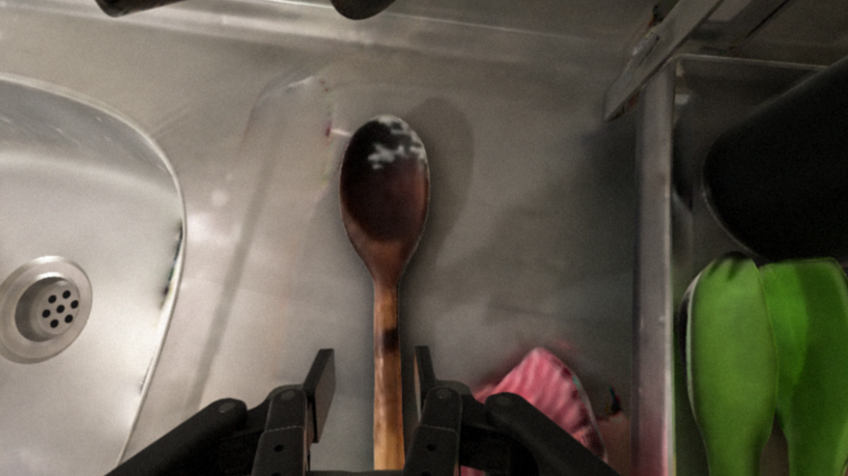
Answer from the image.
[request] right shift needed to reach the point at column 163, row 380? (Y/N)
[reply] N
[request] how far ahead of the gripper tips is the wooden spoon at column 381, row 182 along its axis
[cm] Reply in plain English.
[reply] To be level with the wooden spoon at column 381, row 182, the gripper must still advance 5 cm.
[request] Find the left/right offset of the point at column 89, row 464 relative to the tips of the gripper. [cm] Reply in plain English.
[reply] Lining my fingers up with the point at column 89, row 464 takes a sideways move of 25 cm left.
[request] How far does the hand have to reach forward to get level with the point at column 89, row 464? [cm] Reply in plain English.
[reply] For the fingertips to be even with the point at column 89, row 464, the arm must advance 10 cm.
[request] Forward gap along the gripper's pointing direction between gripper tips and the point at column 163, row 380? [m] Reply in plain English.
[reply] Projected onto the approach axis, the distance from the fingertips to the point at column 163, row 380 comes to 0.02 m.
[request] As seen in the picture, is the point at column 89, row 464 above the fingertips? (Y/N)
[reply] N.
